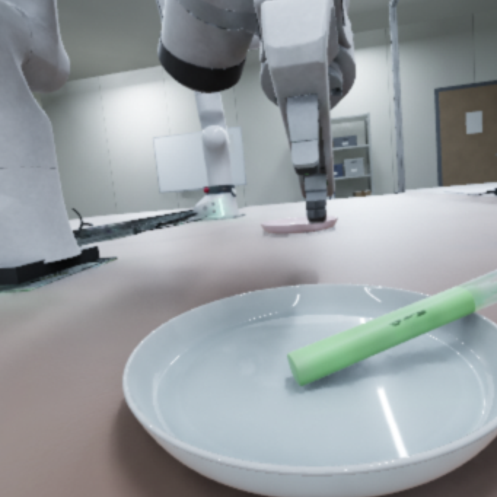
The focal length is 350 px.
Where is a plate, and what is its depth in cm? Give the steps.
Pixel: (279, 228)
Edge pixels: (262, 226), (334, 223)
Size in the image = √((334 - 262)² + (226 - 223)²) = 72 px
Real size ≈ 16.2 cm
Distance from the camera = focal length × real size / size in the image = 350 × 16.2 / 72 = 78.8 cm
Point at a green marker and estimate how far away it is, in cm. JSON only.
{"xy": [419, 315], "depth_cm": 17.7}
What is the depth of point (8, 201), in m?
0.494
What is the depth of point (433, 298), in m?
0.187
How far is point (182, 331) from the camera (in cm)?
22.5
